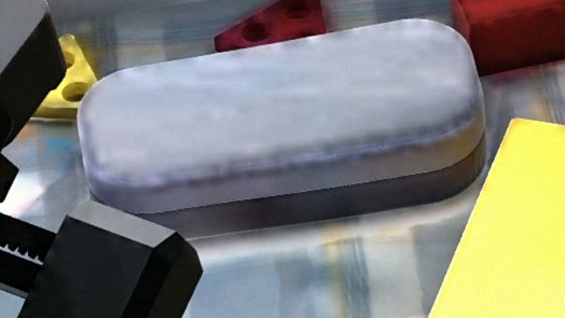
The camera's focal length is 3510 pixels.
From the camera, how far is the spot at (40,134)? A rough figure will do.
143 cm
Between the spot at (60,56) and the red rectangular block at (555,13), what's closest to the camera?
the spot at (60,56)
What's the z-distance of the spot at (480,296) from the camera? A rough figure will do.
128 cm
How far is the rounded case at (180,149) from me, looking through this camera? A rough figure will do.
136 cm
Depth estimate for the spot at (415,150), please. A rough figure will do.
136 cm
